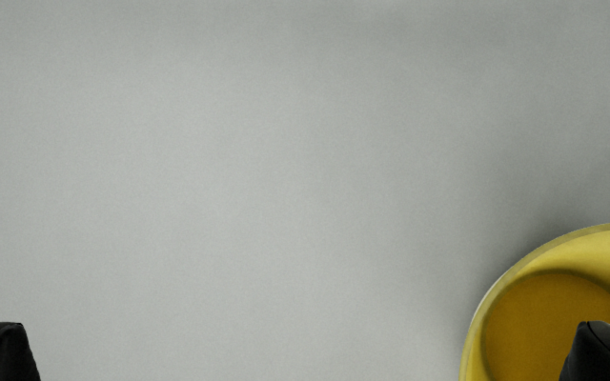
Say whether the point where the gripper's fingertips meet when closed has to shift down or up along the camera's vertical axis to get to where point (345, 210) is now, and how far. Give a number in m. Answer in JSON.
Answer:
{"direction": "up", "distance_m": 0.022}

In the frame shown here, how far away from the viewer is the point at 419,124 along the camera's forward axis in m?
0.229

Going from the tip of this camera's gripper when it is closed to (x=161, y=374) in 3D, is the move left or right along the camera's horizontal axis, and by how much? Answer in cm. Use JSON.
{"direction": "left", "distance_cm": 5.3}

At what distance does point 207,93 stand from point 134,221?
2.18 inches

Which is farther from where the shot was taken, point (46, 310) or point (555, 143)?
point (46, 310)

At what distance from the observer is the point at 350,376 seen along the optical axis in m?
0.225

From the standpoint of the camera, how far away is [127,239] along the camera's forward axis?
24.3 cm

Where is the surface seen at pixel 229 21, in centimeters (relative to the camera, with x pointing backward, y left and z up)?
(-24.4, 2.9, 6.4)

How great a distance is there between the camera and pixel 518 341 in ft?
0.704

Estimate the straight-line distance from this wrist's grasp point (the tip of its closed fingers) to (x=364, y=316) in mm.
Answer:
119

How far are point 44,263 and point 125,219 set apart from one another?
1.44 inches

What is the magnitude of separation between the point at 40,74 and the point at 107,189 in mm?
54

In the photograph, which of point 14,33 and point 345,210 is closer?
point 345,210

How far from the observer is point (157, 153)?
24.4 cm

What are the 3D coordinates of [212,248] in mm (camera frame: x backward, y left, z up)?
(-237, 34, -21)

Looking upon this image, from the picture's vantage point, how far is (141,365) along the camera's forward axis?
0.238 m

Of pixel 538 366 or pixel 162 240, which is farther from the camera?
pixel 162 240

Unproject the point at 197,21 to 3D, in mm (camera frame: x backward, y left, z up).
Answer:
(-246, 41, 64)

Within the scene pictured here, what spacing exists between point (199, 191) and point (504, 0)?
0.424 feet

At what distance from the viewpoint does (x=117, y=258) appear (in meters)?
0.243

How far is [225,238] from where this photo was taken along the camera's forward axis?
23.7 centimetres

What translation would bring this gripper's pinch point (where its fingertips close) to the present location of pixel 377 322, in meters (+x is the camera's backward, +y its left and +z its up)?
(-0.115, -0.025, -0.017)

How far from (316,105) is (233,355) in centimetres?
9.5

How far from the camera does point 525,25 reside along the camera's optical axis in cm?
22.6

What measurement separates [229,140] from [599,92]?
131mm
